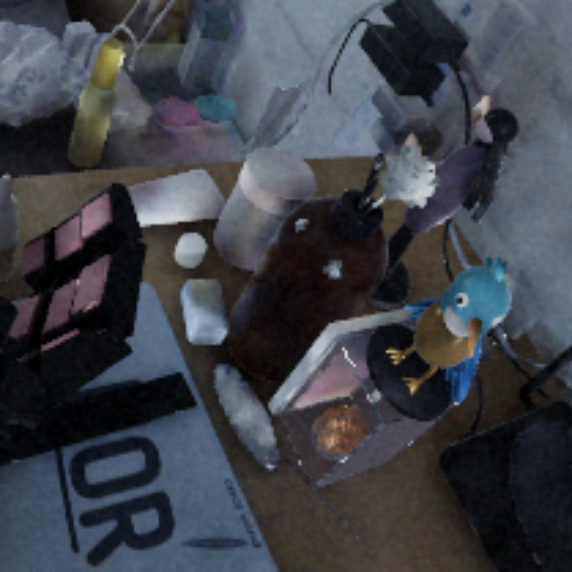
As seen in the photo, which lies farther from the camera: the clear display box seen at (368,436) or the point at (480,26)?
The point at (480,26)
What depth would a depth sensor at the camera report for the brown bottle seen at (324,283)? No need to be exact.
16in
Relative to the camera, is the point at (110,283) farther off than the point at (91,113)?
No
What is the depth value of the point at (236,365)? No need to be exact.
20in
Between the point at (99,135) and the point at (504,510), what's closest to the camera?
The point at (504,510)
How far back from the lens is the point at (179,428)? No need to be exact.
18in
